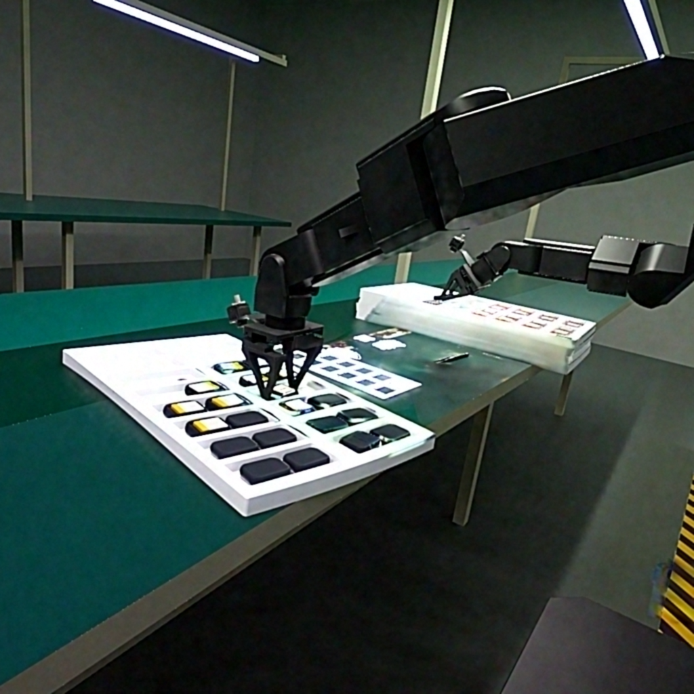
Input: Estimate the real-world distance between the white sheet at <402, 387> and the spot at pixel <665, 57>. Report lengths in mm.
Output: 589 mm
Input: Estimate the real-world distance between the spot at pixel <181, 344> and the spot at pixel <615, 632>. Report lengths in mm.
Output: 1035 mm
Input: Estimate the real-world distance between the spot at pixel <455, 243> and the spot at pixel <583, 645>. Report lengths in mm.
Output: 888 mm
Input: Estimate the real-world distance between the spot at pixel <373, 454> and the spot at pixel <521, 202>. Report lengths in mm.
Output: 318 mm
